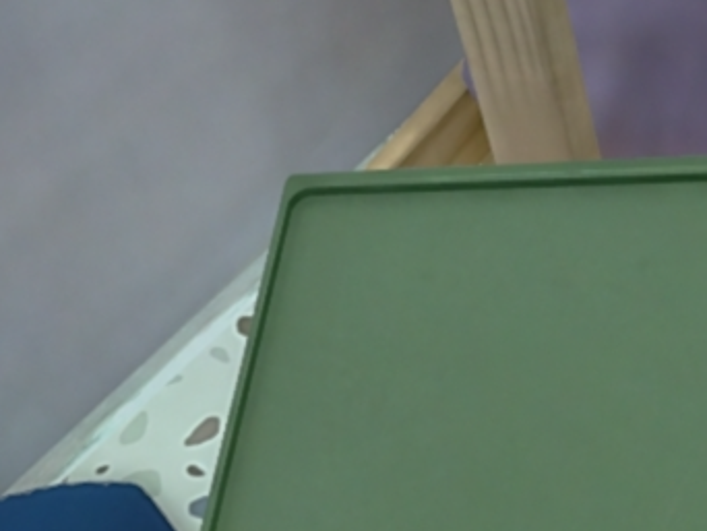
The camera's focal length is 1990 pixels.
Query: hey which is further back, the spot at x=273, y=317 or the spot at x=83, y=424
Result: the spot at x=83, y=424
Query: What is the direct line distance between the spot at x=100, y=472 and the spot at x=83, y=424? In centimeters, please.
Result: ~5.0 centimetres
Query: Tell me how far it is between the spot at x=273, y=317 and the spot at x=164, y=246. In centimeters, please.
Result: ~30.4 centimetres
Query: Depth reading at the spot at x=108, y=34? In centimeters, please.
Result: ~87.9 centimetres
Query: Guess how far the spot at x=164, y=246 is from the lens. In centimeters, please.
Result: ~96.3 centimetres
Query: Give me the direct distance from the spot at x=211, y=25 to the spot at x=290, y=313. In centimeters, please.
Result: ~28.8 centimetres
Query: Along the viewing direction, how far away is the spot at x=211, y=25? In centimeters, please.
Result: ~92.1 centimetres
